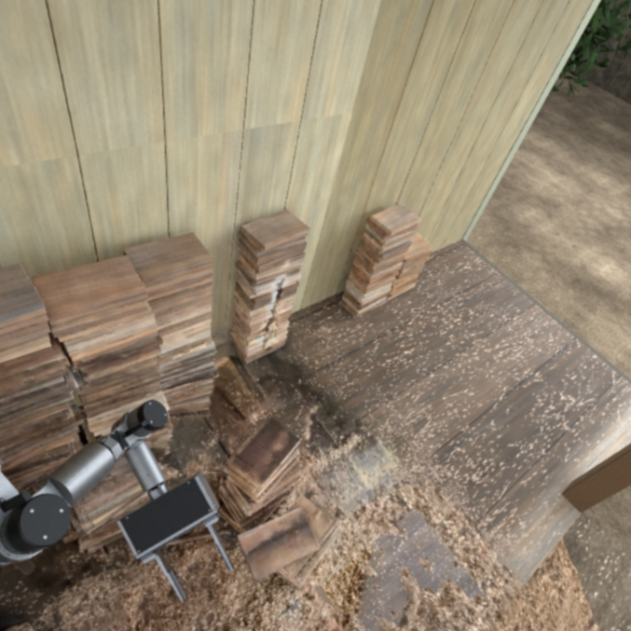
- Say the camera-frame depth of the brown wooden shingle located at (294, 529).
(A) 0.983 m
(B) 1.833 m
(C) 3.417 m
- (A)
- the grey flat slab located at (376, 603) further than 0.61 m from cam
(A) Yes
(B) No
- (A)
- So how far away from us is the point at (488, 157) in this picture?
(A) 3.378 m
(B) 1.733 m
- (B)
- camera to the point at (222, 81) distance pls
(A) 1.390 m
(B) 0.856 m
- (B)
